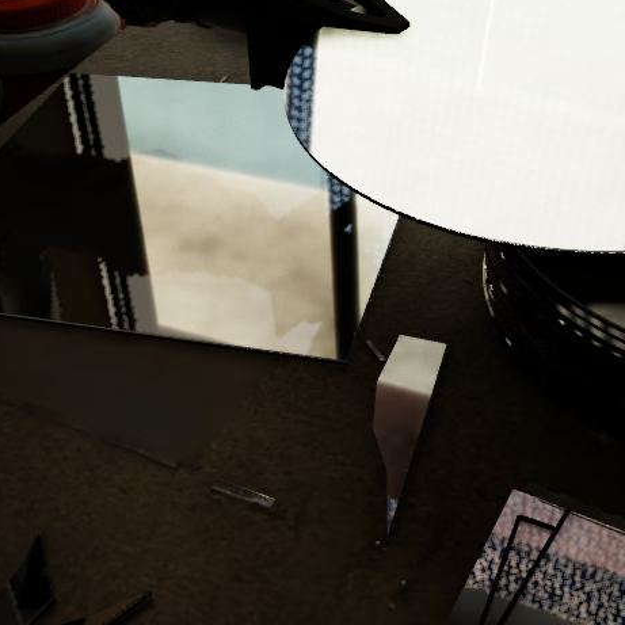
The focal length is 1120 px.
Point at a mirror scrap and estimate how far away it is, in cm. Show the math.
Location: (410, 368)
Endpoints: (373, 431), (418, 444)
Apparent size = √((418 - 373)² + (444 - 431)²) = 47 px
Physical size ≈ 2.4 cm
Distance = focal length · physical size / apparent size = 1120 · 2.4 / 47 = 57.2 cm
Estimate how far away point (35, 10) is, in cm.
163.1
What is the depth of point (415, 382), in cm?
60.1
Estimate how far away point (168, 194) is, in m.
0.782
